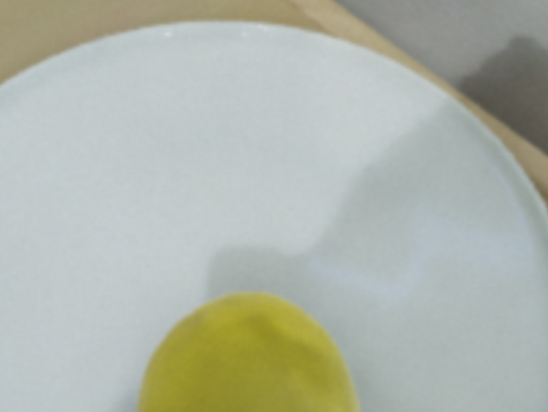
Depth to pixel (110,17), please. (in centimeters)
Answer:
around 36 centimeters
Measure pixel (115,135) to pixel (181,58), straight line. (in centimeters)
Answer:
around 5 centimeters
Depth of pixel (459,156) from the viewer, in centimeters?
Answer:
around 29 centimeters
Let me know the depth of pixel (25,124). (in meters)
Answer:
around 0.30 meters
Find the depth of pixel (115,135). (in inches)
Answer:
around 12 inches
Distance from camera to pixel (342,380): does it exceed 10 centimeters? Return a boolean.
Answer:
true
